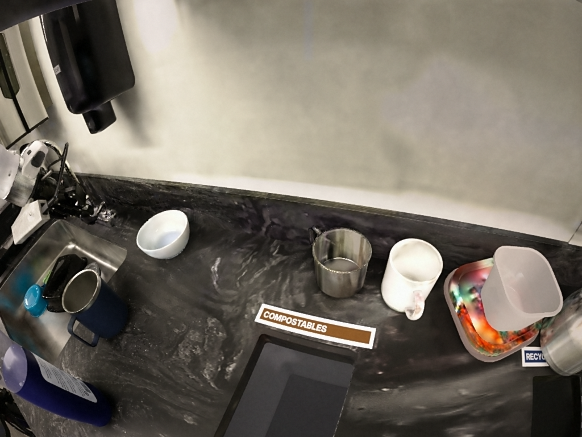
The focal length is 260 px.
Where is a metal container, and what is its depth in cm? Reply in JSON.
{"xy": [331, 252], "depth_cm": 44.2}
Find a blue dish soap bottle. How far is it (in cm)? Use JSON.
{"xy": [88, 403], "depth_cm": 21.8}
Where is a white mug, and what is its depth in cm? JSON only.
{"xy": [410, 255], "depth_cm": 37.2}
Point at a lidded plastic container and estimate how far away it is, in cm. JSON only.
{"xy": [476, 355], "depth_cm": 25.0}
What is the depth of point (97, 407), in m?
0.23
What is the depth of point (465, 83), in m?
0.22
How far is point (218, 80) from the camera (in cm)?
32.7
